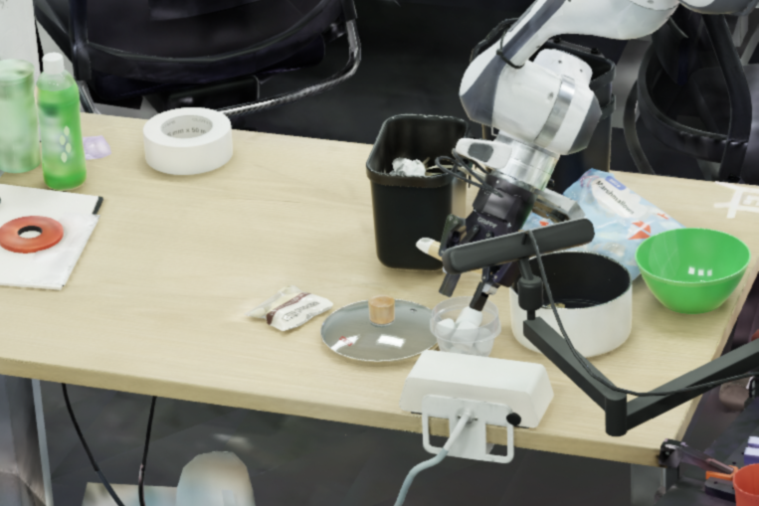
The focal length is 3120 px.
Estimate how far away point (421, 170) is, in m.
4.419
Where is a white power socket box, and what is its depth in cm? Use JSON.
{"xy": [458, 375], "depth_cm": 405.4}
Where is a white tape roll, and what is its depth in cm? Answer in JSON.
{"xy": [168, 148], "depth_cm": 470.7}
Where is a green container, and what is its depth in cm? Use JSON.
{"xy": [8, 99], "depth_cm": 470.5}
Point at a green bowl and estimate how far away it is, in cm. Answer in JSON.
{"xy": [700, 279], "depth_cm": 433.5}
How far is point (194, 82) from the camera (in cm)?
573.8
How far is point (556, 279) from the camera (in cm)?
429.6
